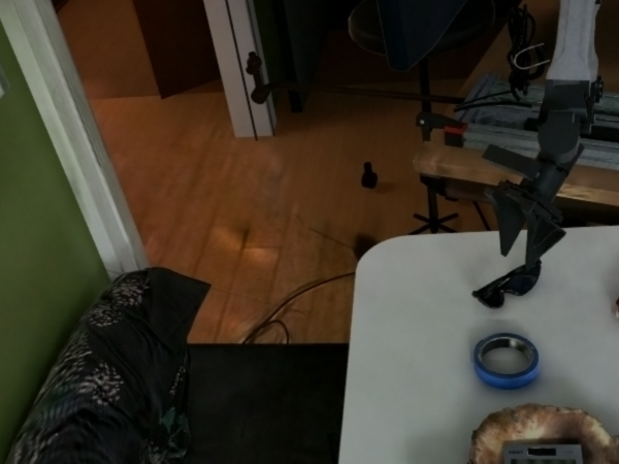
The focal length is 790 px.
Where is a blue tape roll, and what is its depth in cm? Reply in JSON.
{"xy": [527, 372], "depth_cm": 116.4}
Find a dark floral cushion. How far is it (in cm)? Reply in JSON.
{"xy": [117, 411], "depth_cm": 133.1}
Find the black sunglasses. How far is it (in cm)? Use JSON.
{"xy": [493, 299], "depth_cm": 132.3}
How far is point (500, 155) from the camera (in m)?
1.197
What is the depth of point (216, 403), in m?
1.521
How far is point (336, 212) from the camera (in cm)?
282.0
